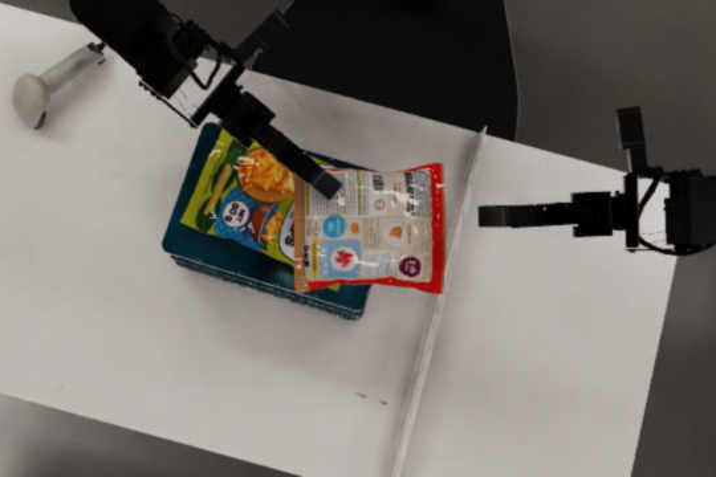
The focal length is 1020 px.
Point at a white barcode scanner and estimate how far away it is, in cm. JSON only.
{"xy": [24, 98], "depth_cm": 157.8}
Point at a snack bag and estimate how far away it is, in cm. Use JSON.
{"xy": [394, 212], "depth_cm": 129.4}
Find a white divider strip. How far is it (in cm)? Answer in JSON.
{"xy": [452, 253], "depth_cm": 158.3}
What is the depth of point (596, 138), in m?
2.460
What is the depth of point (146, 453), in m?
2.285
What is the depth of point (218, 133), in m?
1.474
